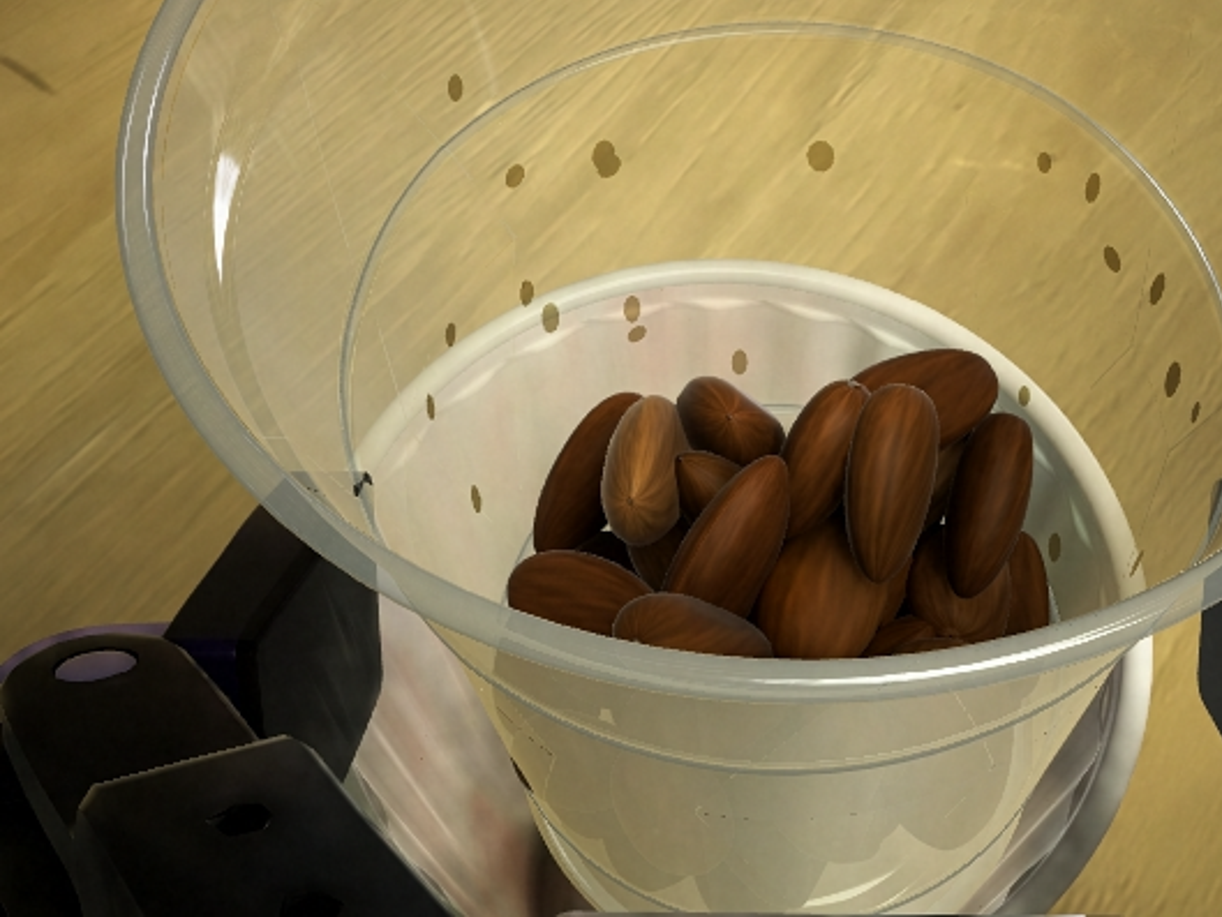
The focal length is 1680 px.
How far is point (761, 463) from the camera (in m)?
0.180
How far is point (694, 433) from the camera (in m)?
0.190
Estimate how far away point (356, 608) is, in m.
0.142
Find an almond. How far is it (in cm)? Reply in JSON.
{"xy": [860, 442], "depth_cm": 17.8}
